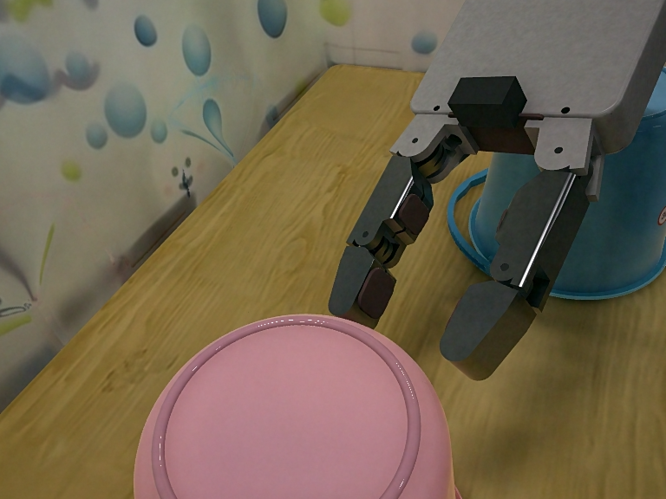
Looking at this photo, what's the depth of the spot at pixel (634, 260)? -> 0.516 m
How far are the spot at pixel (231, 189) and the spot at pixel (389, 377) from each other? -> 0.488 m
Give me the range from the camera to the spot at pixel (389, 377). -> 0.286 m
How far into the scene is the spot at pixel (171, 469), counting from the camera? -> 0.260 m
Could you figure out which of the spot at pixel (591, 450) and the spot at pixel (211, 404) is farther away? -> The spot at pixel (591, 450)
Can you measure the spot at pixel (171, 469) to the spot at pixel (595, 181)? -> 0.287 m
